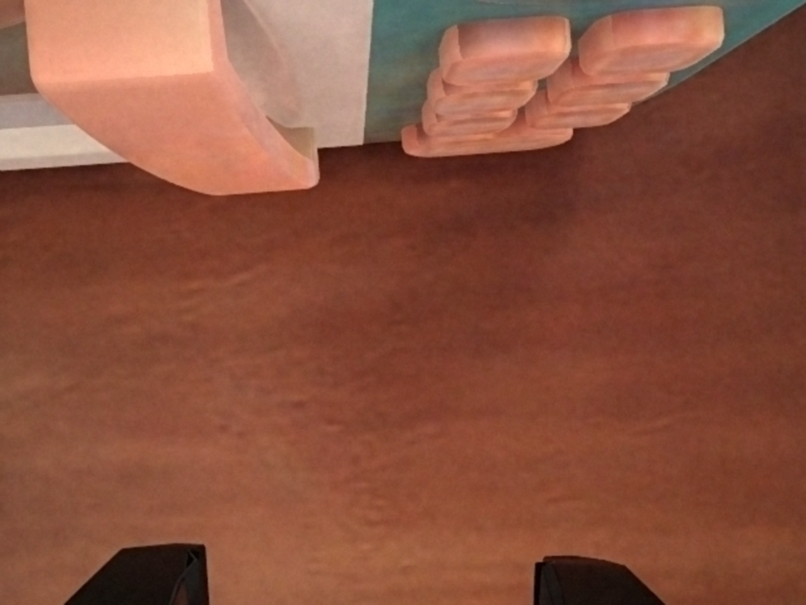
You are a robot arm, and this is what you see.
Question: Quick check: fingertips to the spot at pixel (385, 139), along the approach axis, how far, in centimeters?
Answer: Approx. 9.5 centimeters.

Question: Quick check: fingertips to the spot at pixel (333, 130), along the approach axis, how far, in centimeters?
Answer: Approx. 7.9 centimeters.

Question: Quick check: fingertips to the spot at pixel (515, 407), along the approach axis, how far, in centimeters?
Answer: Approx. 8.1 centimeters.

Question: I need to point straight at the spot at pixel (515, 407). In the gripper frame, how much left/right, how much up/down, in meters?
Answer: You'd move 0.032 meters right and 0.025 meters down.

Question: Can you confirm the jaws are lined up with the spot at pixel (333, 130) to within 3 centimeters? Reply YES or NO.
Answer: NO

